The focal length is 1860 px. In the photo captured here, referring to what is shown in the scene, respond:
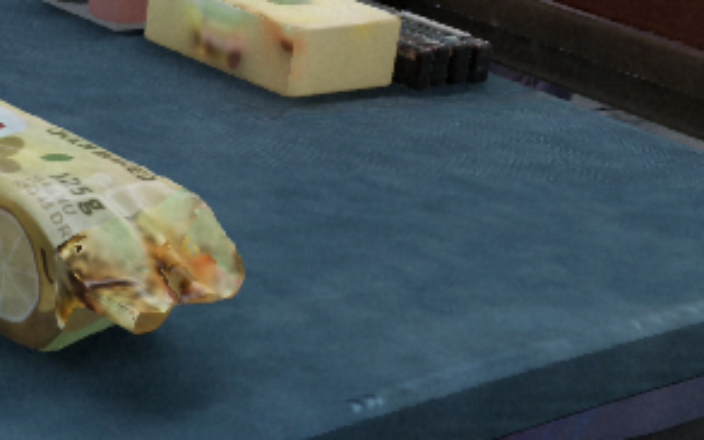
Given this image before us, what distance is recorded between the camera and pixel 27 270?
545 mm

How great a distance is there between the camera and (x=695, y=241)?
74.8 cm

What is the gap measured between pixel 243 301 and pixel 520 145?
0.254 meters

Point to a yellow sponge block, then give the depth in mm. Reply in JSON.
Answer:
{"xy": [282, 15], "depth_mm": 859}

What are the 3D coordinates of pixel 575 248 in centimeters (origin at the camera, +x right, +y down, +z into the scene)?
(8.5, 1.1, 71.8)

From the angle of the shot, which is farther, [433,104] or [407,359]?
[433,104]

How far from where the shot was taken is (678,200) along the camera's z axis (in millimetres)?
795

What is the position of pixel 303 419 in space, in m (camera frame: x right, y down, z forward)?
(-0.014, 0.058, 0.543)

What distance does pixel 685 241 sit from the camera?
746mm

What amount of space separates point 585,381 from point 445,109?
261 mm

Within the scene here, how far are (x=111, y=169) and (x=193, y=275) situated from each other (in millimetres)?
43

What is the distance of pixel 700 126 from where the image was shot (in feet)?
4.998

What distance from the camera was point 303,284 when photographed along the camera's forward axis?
64.1cm

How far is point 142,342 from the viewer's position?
1.886ft

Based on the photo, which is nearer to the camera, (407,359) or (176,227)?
(176,227)

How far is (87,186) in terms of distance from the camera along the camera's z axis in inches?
21.70

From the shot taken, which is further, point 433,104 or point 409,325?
point 433,104

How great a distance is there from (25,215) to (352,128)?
0.306 meters
